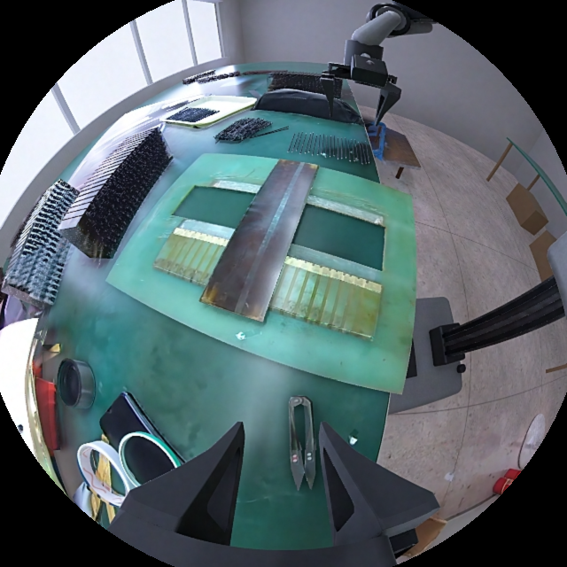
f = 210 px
Operator: How far is the green fixture board @ (x=356, y=313) from me, looking through this camera?
Robot: 199 millimeters
Operator: Depth estimate for the short black cylinder @ (x=79, y=394), please.
Robot: 136 millimeters
Operator: I'd like the distance from the camera to the black phone @ (x=135, y=420).
Robot: 147 millimeters
Operator: The brown flat plate @ (x=256, y=244) — depth?
Robot: 229 millimeters
Operator: Tell me the distance between the camera and the black bag @ (x=307, y=104).
Robot: 398 millimeters
Operator: Distance from camera: which is greater, point (x=261, y=244) or the white tray @ (x=235, y=104)?
Robot: The white tray @ (x=235, y=104)
